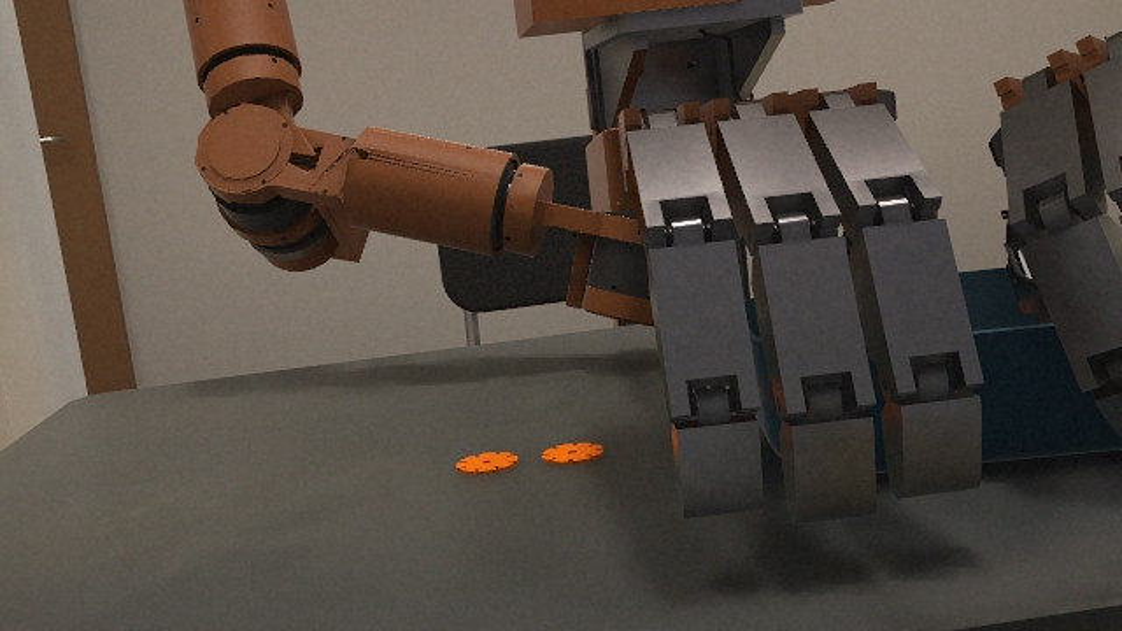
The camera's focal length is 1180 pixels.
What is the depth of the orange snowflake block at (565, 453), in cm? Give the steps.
Real size ≈ 3.2 cm
Edge pixels: (543, 453), (602, 453)
Apparent size = 602 - 543 = 59 px
Depth = focal length * real size / apparent size = 1180 * 3.2 / 59 = 64.0 cm
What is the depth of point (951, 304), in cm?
41.8
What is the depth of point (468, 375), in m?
0.836
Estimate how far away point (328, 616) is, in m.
0.439
